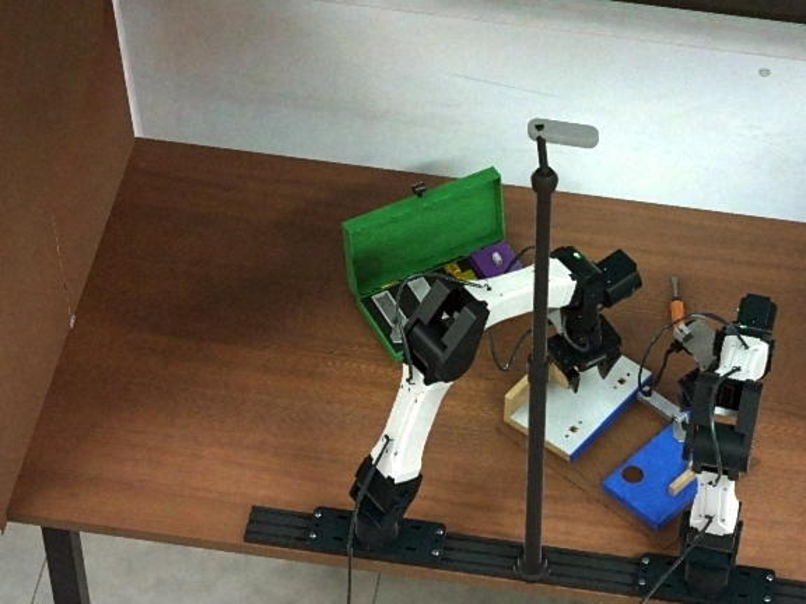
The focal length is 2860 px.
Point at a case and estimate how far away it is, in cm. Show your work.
Position in the image: (437, 213)
Opposite edges: (356, 299), (503, 221)
Size in the image = sqrt((503 - 356)**2 + (299 - 221)**2) = 166 px
Actual size ~ 27.7 cm
Distance from the camera = focal length * actual size / size in the image = 2860 * 27.7 / 166 = 477.2 cm
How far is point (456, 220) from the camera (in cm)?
461.9
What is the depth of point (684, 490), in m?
4.335
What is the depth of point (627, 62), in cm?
452.2
